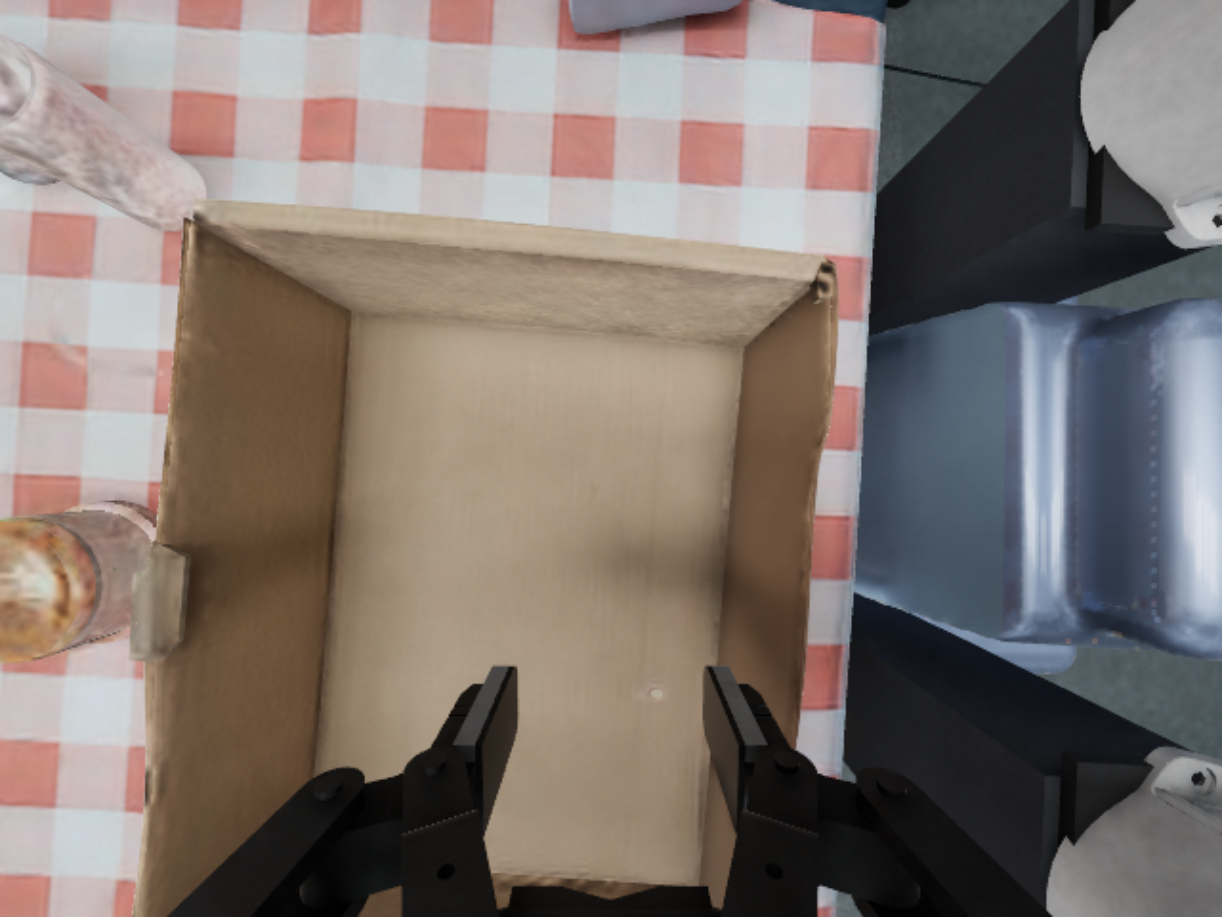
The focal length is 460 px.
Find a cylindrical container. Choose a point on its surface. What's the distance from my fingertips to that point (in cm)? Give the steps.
Where the fingertips would meet: at (610, 699), depth: about 13.9 cm
Cylindrical container: at (62, 142), depth: about 21.6 cm
Forward = object depth - fingertip depth = 21.6 - 13.9 = 7.7 cm
Right of the fingertips: about -25.6 cm
Down from the fingertips: about -22.0 cm
Straight-line distance = sqrt(forward^2 + right^2 + down^2) = sqrt(7.7^2 + (-25.6)^2 + (-22.0)^2) = 34.6 cm
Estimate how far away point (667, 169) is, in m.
0.29
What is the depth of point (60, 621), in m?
0.23
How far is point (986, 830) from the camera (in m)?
0.33
